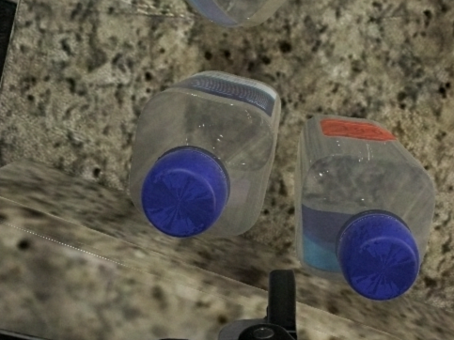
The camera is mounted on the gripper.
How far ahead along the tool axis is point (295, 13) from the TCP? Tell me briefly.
About 21.4 cm, forward only.
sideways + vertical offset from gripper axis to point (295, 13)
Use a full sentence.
2.9 cm to the left and 9.1 cm up should do it.
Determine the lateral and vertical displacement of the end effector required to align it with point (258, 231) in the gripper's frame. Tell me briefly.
Shift 5.5 cm to the left and 5.5 cm down.
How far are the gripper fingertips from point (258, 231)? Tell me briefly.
About 23.1 cm.
